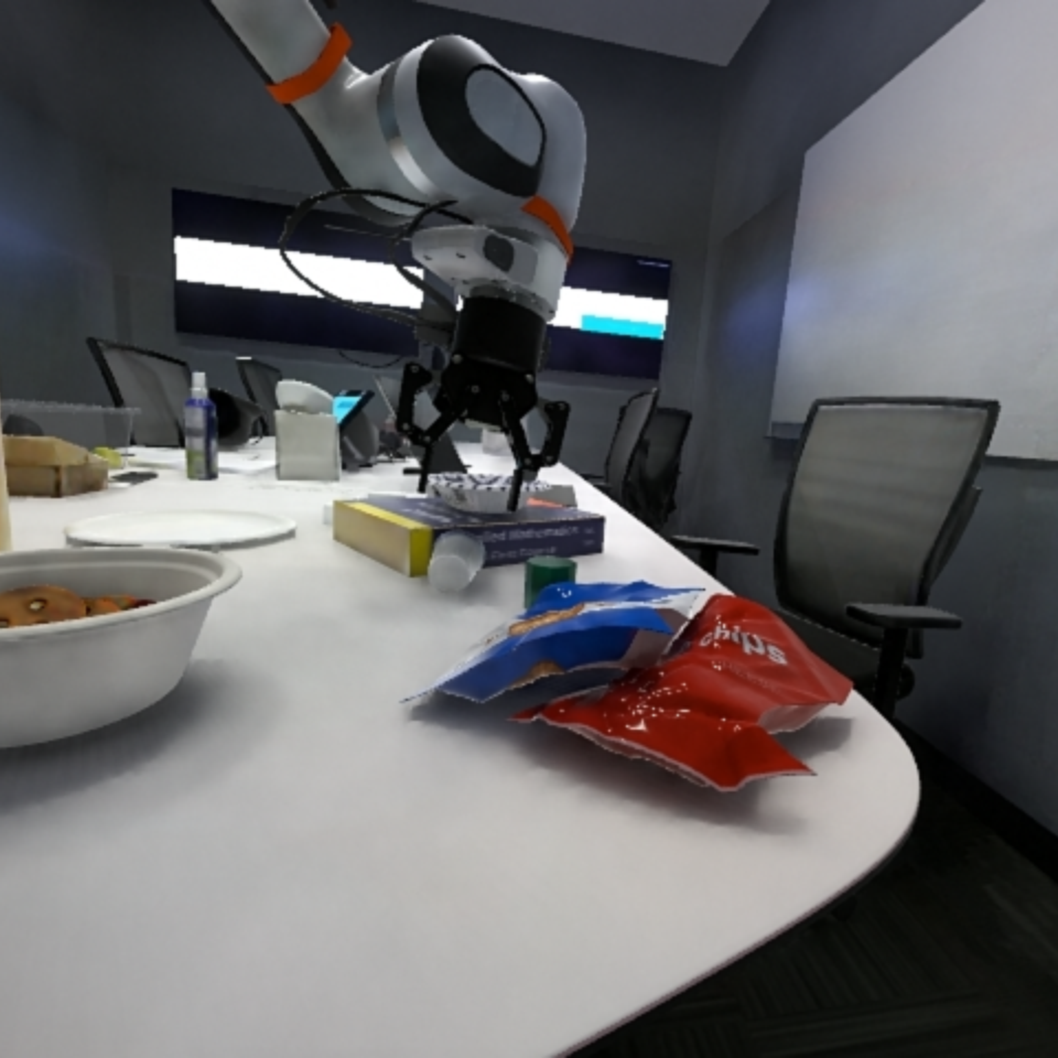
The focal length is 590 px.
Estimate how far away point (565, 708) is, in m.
0.261
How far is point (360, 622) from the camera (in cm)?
40.8
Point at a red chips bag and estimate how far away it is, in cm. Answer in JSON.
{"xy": [726, 726], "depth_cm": 23.7}
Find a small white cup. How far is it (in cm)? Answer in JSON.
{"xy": [452, 576], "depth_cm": 48.5}
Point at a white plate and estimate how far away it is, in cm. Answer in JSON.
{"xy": [179, 527], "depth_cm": 64.9}
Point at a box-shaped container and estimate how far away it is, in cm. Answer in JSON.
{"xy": [307, 428], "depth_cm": 112.7}
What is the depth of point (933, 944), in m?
1.127
